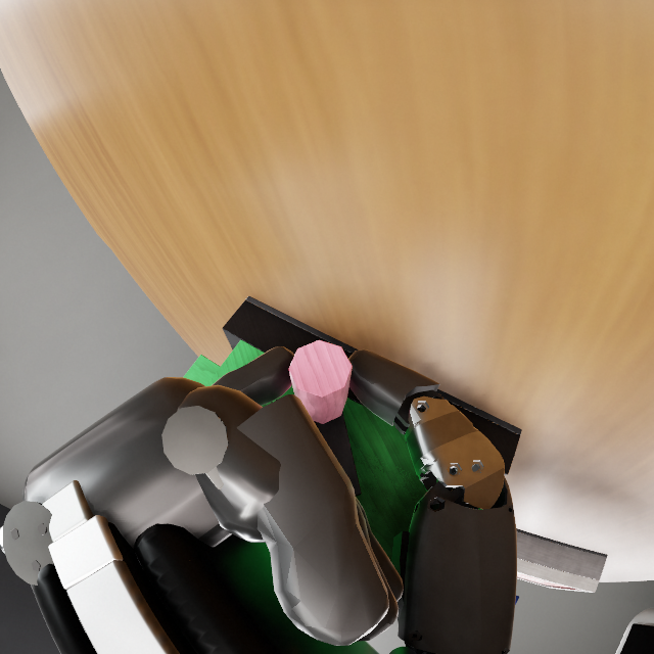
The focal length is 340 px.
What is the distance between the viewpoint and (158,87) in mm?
83

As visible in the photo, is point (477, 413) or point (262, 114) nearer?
point (262, 114)

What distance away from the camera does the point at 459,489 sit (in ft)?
0.272

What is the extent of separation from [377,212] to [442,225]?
0.059 ft

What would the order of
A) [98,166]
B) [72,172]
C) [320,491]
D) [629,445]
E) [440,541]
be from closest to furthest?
1. [320,491]
2. [440,541]
3. [629,445]
4. [98,166]
5. [72,172]

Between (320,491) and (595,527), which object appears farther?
(595,527)

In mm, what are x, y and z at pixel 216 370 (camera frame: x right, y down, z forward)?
(-49, 19, 144)

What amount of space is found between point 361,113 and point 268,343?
0.353ft

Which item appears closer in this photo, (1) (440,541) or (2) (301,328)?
(1) (440,541)

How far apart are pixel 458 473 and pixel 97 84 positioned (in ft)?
0.632

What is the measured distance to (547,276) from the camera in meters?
0.071

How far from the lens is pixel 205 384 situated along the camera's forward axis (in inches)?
5.52

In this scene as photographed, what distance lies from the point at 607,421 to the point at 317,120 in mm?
139

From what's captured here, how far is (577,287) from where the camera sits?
0.222 feet

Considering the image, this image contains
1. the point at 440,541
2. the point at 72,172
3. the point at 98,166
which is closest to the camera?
the point at 440,541

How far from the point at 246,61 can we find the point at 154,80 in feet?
0.139

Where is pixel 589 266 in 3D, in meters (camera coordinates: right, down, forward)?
(0.061, -0.014, 0.062)

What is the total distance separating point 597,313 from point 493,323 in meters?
0.032

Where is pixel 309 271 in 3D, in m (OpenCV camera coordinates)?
(-0.007, -0.021, 0.124)

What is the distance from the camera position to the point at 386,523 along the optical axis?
4.35 inches

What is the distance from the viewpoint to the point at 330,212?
3.75 inches

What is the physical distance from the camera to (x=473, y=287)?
8.8cm

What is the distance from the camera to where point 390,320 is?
0.121 m
